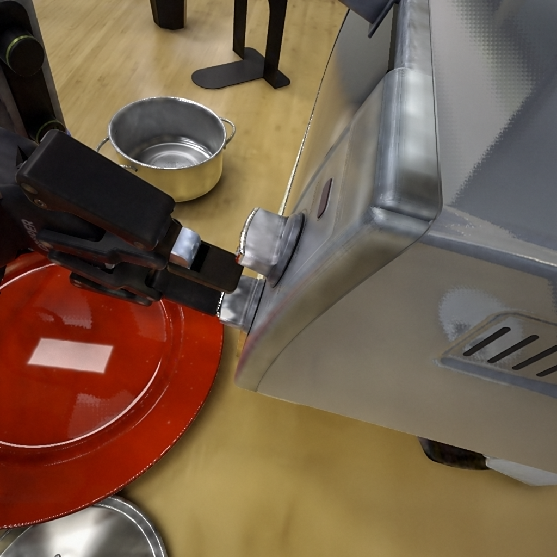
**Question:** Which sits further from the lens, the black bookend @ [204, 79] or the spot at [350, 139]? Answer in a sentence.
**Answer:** The black bookend @ [204, 79] is deeper.

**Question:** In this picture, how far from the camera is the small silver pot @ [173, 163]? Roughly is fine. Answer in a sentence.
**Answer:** It's about 44 centimeters away.

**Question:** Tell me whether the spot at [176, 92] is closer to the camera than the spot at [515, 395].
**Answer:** nope

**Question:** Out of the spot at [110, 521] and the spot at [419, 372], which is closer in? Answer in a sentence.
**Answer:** The closer one is the spot at [419, 372].

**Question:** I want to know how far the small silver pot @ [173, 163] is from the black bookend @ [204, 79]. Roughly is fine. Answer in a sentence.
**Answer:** My estimate is 19 centimeters.

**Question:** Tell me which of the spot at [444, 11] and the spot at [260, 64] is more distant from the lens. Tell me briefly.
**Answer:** The spot at [260, 64].

